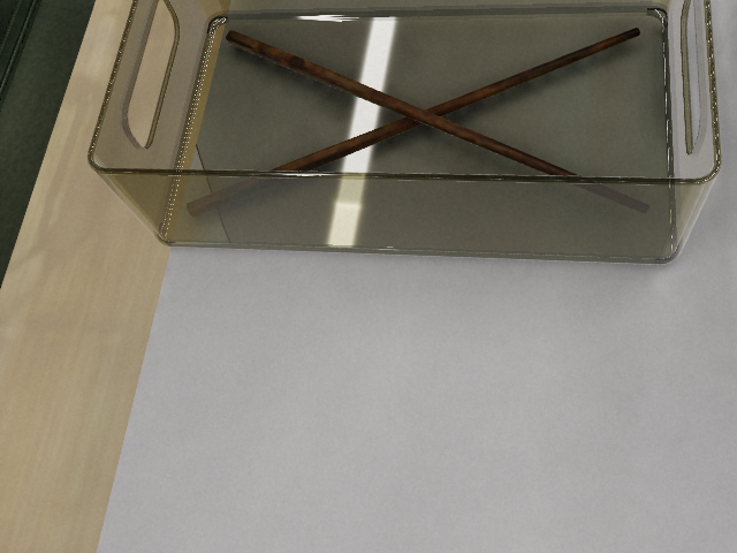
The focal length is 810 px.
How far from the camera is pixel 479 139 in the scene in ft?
1.28

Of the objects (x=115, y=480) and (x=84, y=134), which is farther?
(x=84, y=134)

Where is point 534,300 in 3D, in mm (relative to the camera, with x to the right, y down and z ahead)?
(77, 11, 372)

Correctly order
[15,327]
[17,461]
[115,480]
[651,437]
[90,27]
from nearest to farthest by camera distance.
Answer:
[651,437] → [115,480] → [17,461] → [15,327] → [90,27]

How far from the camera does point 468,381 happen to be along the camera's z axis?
36.0 cm

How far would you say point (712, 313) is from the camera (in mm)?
357

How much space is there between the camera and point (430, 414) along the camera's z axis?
0.36 m

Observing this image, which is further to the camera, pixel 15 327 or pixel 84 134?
pixel 84 134

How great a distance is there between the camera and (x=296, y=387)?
371 mm

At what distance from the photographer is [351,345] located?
376 millimetres

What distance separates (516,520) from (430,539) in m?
0.04

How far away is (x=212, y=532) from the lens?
0.35 metres

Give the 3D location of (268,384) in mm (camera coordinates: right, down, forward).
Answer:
(-46, 50, 373)

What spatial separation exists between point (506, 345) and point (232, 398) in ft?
0.42

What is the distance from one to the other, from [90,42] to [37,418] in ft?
0.80

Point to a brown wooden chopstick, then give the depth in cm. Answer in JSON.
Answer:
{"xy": [468, 99], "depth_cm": 41.3}

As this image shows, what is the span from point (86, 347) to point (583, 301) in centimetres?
25.1

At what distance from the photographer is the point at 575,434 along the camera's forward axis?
0.34 metres
